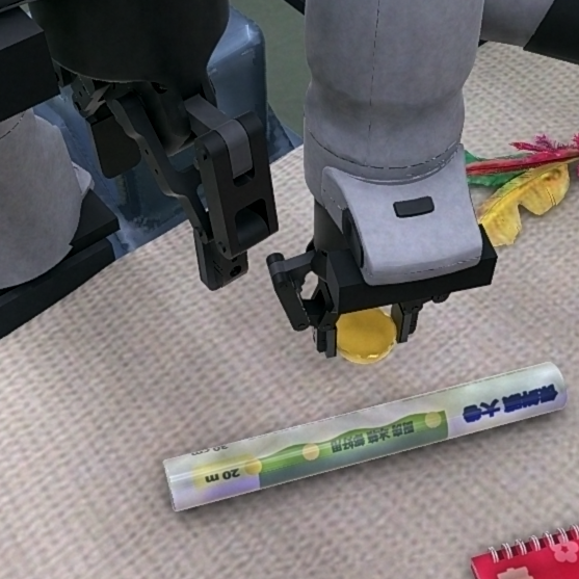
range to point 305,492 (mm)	702
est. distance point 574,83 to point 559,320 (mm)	310
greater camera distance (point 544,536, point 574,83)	point 574,83
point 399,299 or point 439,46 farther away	point 399,299
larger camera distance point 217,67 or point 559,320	point 217,67
